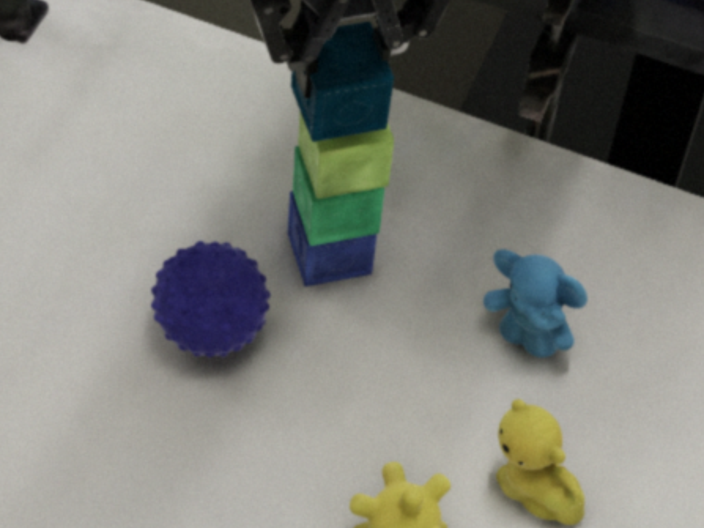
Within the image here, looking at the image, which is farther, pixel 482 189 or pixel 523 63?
pixel 523 63

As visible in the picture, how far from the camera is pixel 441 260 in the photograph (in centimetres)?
143.2

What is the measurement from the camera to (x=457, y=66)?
255.3cm

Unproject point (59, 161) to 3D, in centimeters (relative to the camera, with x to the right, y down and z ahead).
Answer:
(-23.2, -8.1, 146.8)

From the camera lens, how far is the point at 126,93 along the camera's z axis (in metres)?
1.514

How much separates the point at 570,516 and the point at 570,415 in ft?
0.305

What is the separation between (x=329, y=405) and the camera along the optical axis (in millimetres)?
1349

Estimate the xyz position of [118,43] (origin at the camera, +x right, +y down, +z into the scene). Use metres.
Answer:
(-0.195, -0.184, 1.546)

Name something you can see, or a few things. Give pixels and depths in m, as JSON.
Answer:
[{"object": "green cube", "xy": [337, 213], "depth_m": 1.342}, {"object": "blue toy", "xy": [528, 293], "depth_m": 1.325}, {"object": "dark blue cube", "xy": [344, 104], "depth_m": 1.241}, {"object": "purple-blue ball", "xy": [219, 295], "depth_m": 1.307}, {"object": "yellow knobby toy", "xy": [397, 524], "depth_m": 1.241}]

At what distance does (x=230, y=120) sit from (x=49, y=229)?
17.9 cm

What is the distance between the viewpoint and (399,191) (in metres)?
1.470

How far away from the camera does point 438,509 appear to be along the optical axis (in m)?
1.258

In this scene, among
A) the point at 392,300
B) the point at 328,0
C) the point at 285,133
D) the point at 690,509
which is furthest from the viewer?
the point at 285,133

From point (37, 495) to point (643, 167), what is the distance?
74.6 cm

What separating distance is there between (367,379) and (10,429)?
10.28 inches

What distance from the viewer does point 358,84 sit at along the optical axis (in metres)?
1.229

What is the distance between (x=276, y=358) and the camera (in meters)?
1.370

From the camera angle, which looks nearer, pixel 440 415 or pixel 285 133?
pixel 440 415
